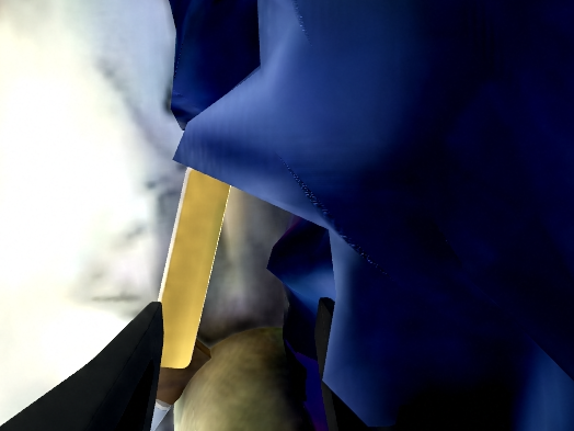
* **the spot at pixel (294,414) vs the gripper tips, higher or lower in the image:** Lower.
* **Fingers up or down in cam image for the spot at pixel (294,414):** Down.
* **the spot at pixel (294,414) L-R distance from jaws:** 20 millimeters right.
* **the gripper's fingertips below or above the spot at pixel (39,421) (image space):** Above.
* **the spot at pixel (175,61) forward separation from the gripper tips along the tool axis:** 76 millimeters.
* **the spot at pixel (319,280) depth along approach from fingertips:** 22 millimeters.
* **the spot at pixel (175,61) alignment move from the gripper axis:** 24 millimeters left, 60 millimeters up.
